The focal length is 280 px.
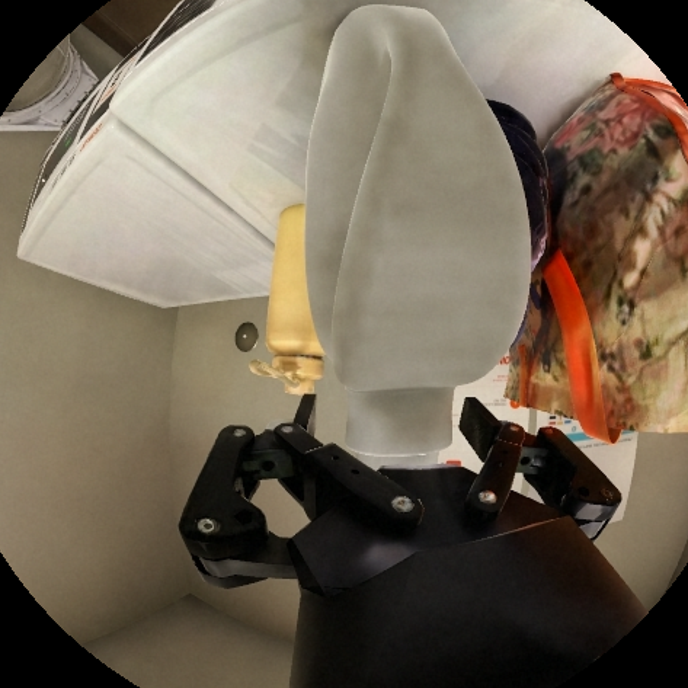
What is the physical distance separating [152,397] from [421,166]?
1.256 metres

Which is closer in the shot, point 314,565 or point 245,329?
point 314,565

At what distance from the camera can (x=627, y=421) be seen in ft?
0.448

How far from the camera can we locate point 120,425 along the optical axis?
81.2cm

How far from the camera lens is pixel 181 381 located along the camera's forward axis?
105.1cm

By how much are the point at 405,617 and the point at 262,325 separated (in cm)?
97.9

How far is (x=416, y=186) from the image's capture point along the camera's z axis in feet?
0.200

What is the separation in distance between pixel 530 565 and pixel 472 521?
41 millimetres

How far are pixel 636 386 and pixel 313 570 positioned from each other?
0.772 feet

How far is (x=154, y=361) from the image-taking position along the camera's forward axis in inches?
39.25

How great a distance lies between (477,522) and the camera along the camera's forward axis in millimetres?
62

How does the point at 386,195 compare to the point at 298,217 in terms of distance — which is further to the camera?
the point at 298,217

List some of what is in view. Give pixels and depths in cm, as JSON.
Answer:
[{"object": "white detergent bottle", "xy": [444, 248], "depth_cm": 6.6}]

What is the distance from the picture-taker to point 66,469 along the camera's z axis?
0.559 meters

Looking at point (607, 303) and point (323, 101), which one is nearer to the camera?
point (323, 101)

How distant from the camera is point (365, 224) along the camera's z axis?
6.7 cm

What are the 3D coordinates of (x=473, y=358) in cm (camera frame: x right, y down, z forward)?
(4.4, 0.5, 9.0)

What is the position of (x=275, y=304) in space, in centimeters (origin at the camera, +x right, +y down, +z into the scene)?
(-8.5, -4.9, 34.3)
